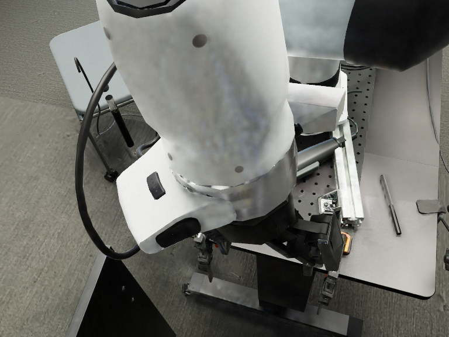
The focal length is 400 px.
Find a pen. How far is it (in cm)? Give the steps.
Pixel: (397, 231)
Edge pixels: (390, 204), (399, 234)
Size in pixels = √((399 - 390)² + (234 - 204)²) = 31 px
Physical size ≈ 6.5 cm
Distance = focal length · physical size / size in pixels = 400 · 6.5 / 31 = 83.9 cm
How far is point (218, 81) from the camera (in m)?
0.17
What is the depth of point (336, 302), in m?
1.48
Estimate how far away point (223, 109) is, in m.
0.19
